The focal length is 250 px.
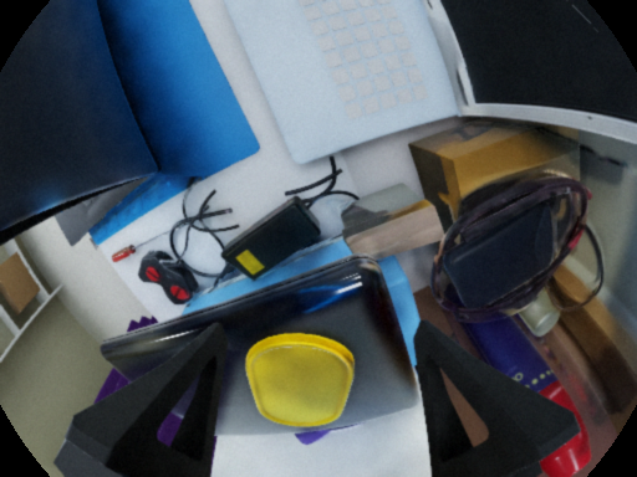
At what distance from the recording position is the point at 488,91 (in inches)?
6.48

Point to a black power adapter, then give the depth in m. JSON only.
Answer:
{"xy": [292, 234], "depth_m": 0.264}

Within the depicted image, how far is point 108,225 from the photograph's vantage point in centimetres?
27.6

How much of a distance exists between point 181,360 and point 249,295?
0.10 meters

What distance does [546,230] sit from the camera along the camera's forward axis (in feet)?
0.58

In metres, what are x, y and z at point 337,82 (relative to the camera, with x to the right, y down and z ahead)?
(0.019, -0.152, 0.207)

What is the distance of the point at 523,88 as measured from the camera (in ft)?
0.41

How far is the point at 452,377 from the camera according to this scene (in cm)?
6.6

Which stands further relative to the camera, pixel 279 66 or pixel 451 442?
pixel 279 66

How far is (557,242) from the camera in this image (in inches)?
8.21

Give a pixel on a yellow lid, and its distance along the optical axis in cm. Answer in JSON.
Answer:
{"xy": [299, 393], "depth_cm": 19.1}

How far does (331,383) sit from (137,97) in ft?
1.20

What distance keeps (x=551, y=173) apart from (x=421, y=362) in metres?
0.24

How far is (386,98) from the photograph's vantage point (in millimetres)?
215

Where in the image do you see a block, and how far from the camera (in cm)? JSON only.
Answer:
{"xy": [403, 229], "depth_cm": 20.3}

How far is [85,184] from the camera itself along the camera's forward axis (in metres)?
0.10

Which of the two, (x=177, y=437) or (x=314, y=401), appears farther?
(x=314, y=401)

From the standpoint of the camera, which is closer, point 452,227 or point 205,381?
point 205,381

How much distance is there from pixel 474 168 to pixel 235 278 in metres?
0.30

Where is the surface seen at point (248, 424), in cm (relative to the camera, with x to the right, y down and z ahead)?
(-9.0, 23.8, 24.6)
